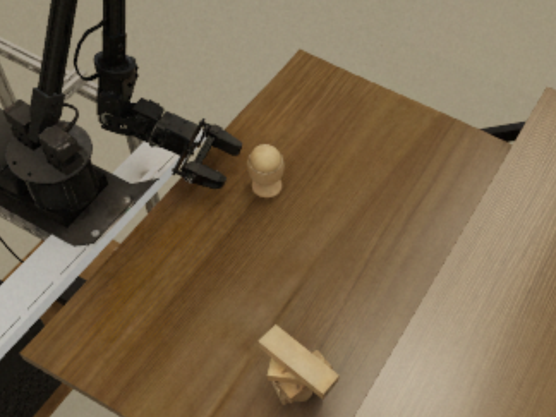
Estimate the distance from the camera to the surface at column 330, row 126. Measure in meters.

Approx. 1.151 metres.

Can you tell me whether the surface at column 553, row 138 or the rectangular block at column 330, row 378 is closer to the camera?

The rectangular block at column 330, row 378.

Give the depth of the surface at column 62, row 342 relative to the camera. Measure in meters.

Approx. 0.950 metres.

